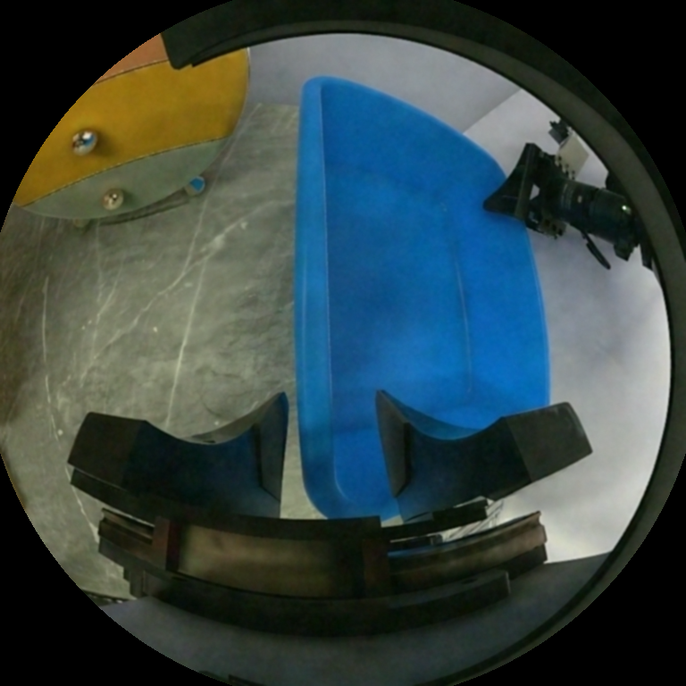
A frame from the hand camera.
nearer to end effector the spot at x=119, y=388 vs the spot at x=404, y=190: The spot at x=119, y=388.
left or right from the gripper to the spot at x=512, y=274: Right.
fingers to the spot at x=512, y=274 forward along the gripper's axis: 16.3 cm.
